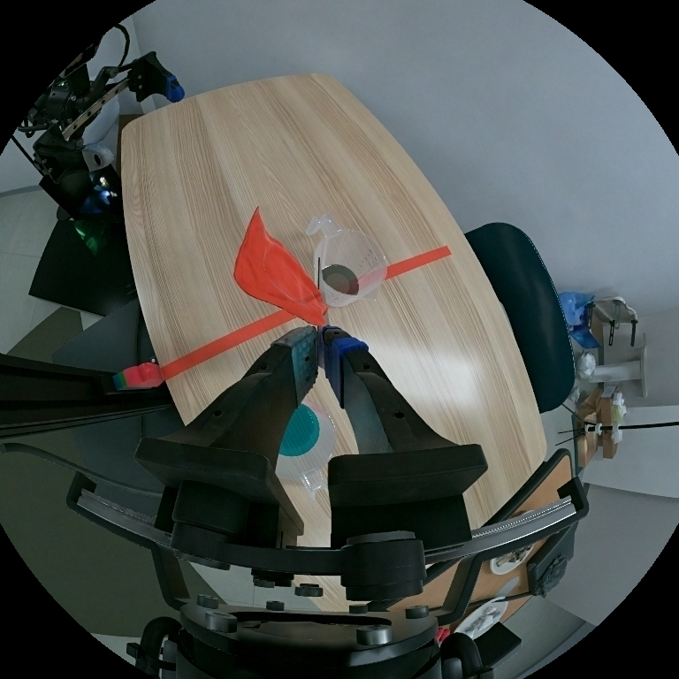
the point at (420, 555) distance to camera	0.030 metres.
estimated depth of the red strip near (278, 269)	0.063 metres.
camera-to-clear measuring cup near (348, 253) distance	0.370 metres.
